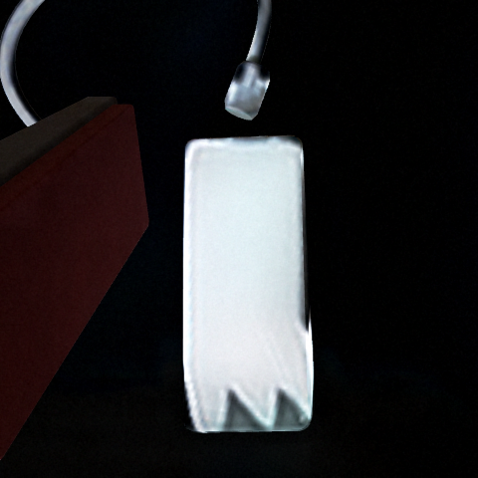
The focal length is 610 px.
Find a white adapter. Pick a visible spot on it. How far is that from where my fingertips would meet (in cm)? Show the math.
Where the fingertips would meet: pixel (317, 160), depth: about 10.6 cm
White adapter: pixel (243, 313), depth: about 15.1 cm
Forward = object depth - fingertip depth = 15.1 - 10.6 = 4.5 cm
Right of the fingertips: about -1.9 cm
Down from the fingertips: about 3.2 cm
Straight-line distance = sqrt(forward^2 + right^2 + down^2) = sqrt(4.5^2 + (-1.9)^2 + 3.2^2) = 5.8 cm
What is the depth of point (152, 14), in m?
0.179
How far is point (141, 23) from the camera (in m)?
0.179
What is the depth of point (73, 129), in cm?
8.2
